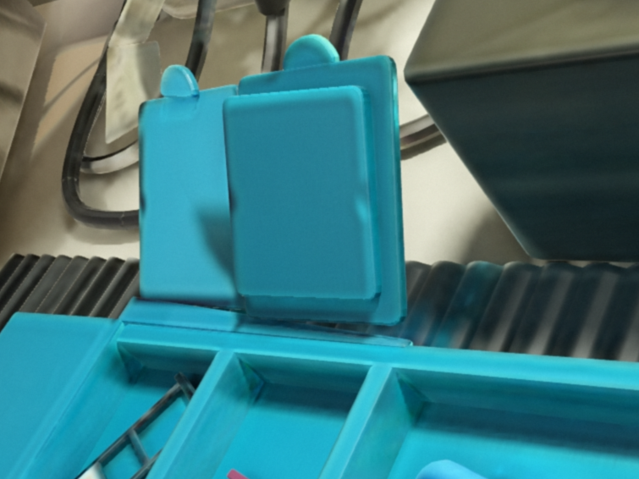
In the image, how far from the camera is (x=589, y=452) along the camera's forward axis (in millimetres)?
163

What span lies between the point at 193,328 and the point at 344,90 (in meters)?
0.07

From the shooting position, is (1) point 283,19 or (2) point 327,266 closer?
(2) point 327,266

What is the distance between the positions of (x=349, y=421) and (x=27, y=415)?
9.3 cm

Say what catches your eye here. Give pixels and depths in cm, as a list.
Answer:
- compartment lid (329, 189): 19.4 cm

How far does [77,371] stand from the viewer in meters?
0.24

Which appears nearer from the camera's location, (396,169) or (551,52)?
(551,52)

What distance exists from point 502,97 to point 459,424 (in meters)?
0.06

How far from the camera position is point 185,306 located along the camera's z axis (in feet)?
0.77

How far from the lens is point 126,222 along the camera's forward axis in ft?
0.98

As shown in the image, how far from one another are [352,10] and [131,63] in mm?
94

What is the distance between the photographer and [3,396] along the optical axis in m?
0.25

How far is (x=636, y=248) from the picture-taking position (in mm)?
184

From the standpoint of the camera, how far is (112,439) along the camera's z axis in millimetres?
236

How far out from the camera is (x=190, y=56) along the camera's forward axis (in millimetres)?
310

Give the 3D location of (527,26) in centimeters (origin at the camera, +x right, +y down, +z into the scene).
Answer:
(3.4, -3.4, 16.5)

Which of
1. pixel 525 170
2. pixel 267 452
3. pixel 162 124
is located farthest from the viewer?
pixel 162 124

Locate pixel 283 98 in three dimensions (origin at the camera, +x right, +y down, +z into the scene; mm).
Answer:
(-7, -27, 200)
